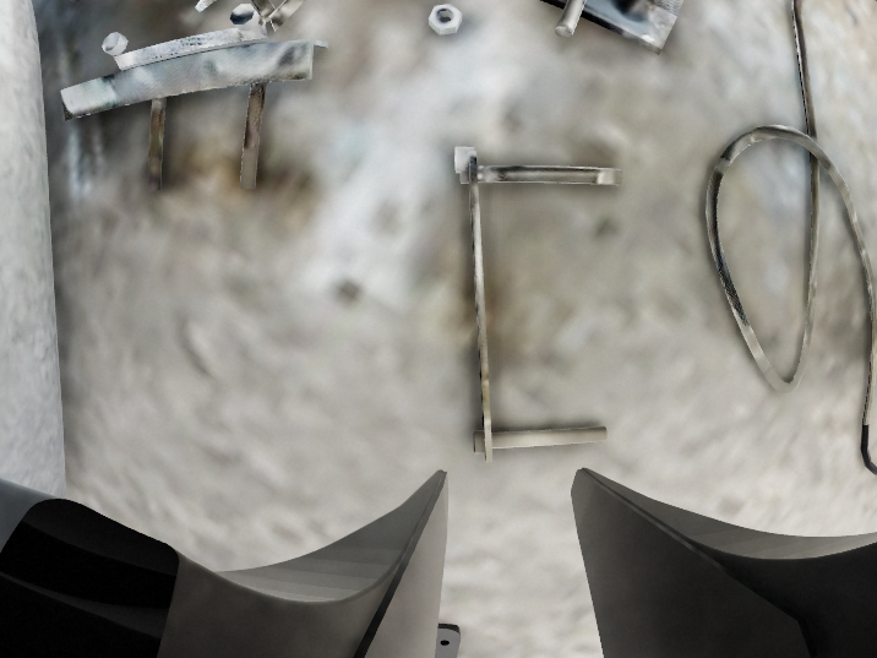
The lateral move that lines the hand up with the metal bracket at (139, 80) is 0.171 m to the left.
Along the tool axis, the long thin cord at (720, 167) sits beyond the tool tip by 0.132 m.
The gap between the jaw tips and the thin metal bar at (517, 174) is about 0.129 m.
